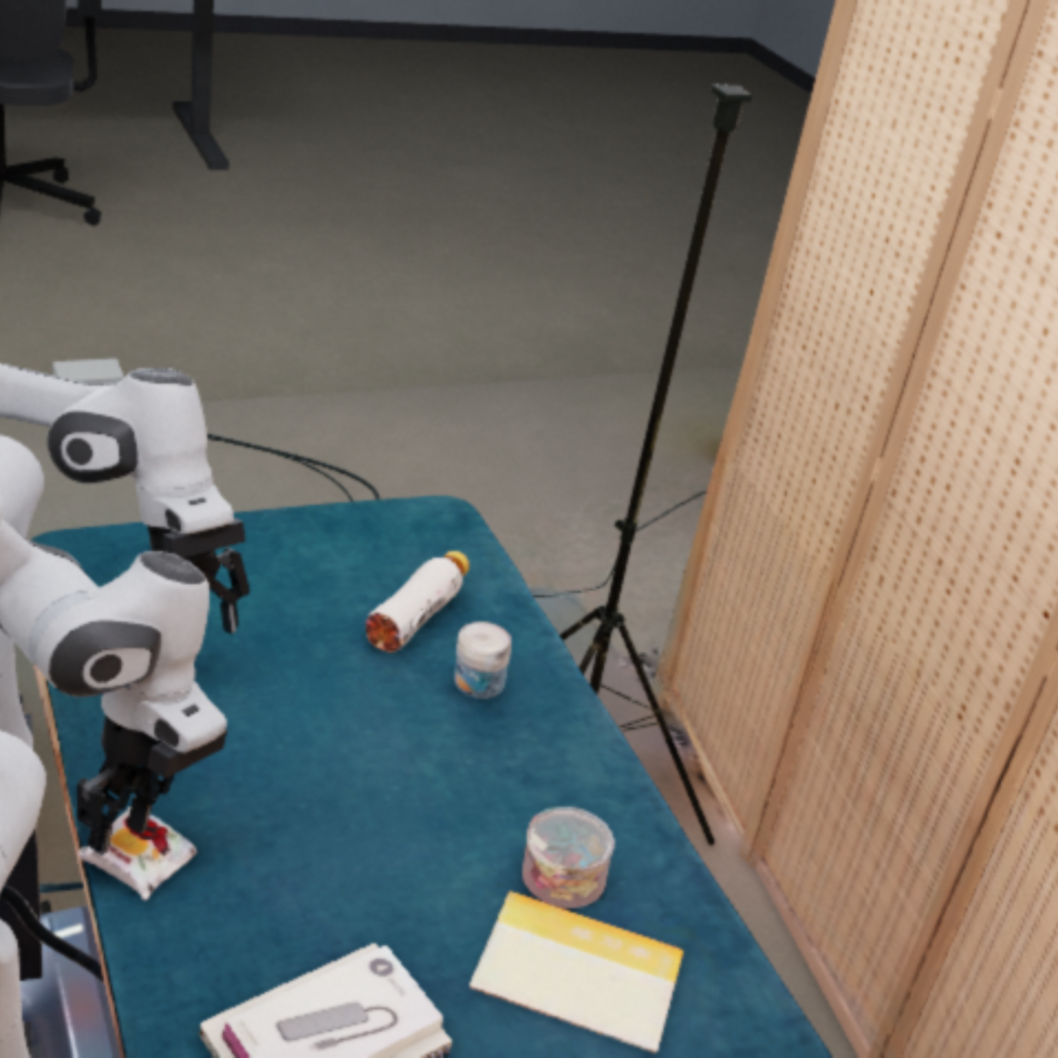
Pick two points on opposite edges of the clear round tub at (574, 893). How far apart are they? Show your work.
Physical size ≈ 9.7 cm
Opposite edges: (522, 872), (603, 887)
Apparent size = sqrt((603 - 522)^2 + (887 - 872)^2) = 82 px
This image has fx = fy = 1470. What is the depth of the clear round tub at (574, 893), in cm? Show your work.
Depth = focal length * physical size / apparent size = 1470 * 9.7 / 82 = 173.9 cm
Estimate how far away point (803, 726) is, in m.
2.65
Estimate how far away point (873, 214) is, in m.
2.35
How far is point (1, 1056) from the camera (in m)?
1.29
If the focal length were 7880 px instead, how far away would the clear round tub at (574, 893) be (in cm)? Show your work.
Depth = focal length * physical size / apparent size = 7880 * 9.7 / 82 = 932.1 cm
